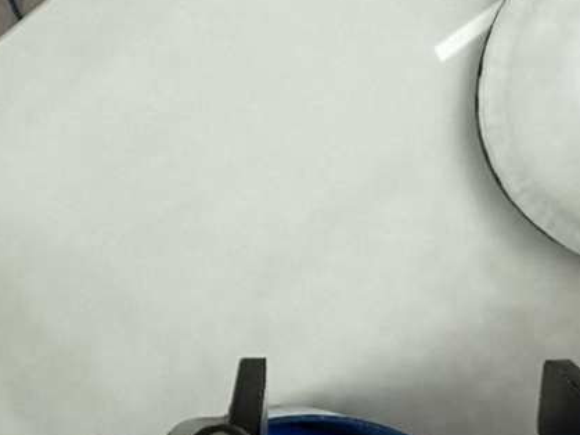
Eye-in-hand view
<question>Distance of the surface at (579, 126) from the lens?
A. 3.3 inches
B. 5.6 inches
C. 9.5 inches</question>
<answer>C</answer>
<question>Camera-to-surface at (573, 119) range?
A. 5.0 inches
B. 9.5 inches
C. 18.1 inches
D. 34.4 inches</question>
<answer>B</answer>
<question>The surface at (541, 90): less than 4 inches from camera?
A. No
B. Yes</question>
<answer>A</answer>
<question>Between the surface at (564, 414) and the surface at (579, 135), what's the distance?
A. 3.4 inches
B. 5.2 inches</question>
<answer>B</answer>
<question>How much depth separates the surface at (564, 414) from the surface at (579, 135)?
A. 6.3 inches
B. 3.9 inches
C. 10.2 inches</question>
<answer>B</answer>
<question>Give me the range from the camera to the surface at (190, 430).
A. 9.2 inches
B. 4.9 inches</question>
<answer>B</answer>
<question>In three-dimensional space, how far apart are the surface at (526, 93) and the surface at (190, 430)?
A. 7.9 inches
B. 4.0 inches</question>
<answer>A</answer>
